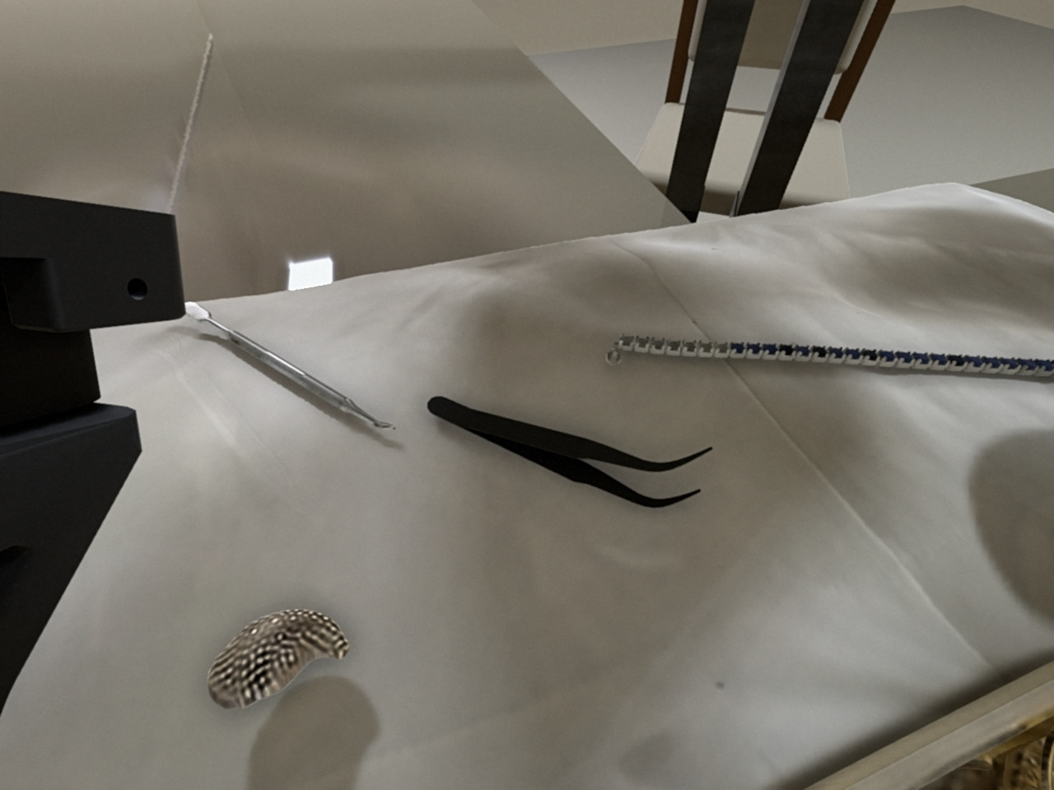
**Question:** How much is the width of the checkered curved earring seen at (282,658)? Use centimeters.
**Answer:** 1.7 centimeters.

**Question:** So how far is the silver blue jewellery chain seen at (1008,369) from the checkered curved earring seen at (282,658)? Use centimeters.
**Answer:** 26.0 centimeters.

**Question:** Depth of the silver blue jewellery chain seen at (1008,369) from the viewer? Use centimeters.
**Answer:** 18.0 centimeters.

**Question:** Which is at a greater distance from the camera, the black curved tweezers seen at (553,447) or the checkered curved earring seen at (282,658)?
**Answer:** The black curved tweezers.

